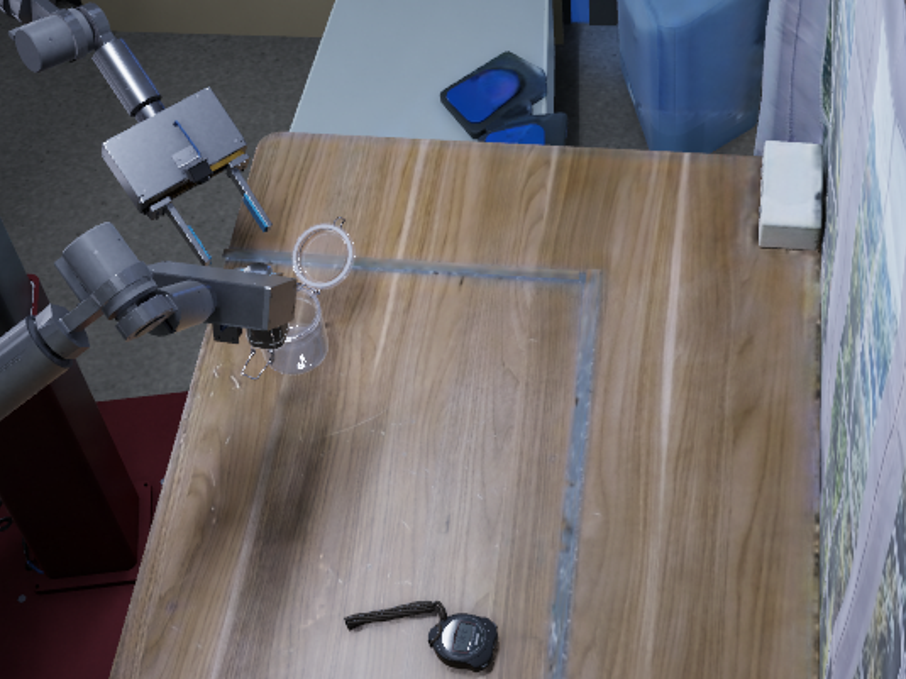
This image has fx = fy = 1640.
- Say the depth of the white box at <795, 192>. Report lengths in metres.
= 2.01
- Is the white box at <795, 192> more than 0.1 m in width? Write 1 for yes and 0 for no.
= 0
